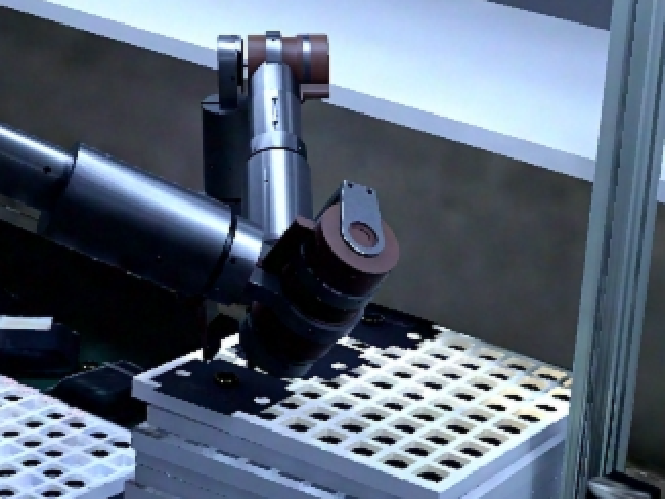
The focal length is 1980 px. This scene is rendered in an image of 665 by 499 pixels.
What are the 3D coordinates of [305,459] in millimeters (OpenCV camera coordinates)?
(-23, 186, 1772)

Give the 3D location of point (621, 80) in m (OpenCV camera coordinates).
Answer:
(0.244, -0.143, 1.661)

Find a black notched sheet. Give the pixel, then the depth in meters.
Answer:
[385, 336], 2.029 meters

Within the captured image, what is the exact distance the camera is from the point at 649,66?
1.64m

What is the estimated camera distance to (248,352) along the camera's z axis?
1518 mm

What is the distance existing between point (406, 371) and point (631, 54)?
1.486ft

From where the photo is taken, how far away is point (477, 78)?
1999 millimetres

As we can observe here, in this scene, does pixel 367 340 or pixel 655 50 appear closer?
pixel 655 50

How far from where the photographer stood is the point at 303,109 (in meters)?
2.56

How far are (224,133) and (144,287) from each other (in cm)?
105.7

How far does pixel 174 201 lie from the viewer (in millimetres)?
1435

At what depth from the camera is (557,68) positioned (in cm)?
206.6

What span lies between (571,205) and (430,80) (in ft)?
1.21

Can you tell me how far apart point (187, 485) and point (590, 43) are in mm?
698

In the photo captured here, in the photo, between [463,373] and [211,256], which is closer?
[211,256]

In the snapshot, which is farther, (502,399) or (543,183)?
(543,183)

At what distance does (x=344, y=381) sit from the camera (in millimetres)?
1914

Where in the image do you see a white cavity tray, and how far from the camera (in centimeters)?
(105, 475), 218.6 centimeters

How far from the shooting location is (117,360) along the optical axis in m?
2.52
